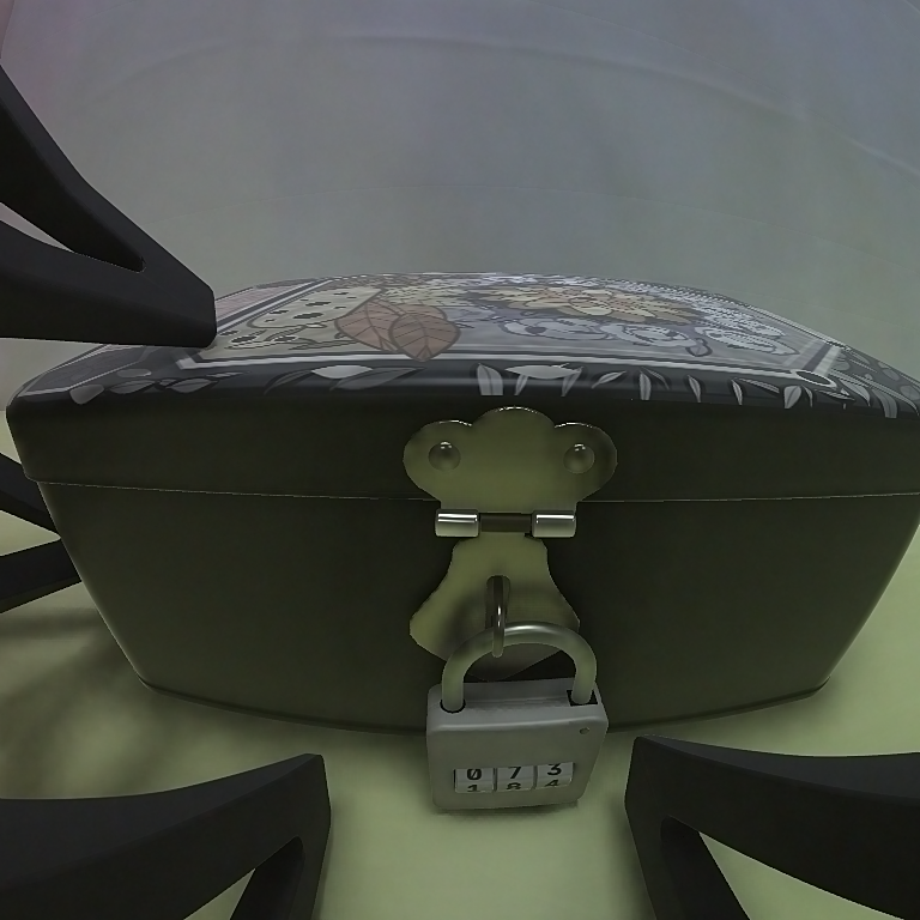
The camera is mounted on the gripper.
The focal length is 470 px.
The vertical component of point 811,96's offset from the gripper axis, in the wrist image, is 310 mm up.
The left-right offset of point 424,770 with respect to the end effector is 9 mm left.
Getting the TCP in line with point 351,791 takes 22 mm left and 8 mm down.
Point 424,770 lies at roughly 72 mm from the camera.
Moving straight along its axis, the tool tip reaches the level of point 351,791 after 8 mm.
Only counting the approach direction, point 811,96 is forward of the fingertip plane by 117 mm.
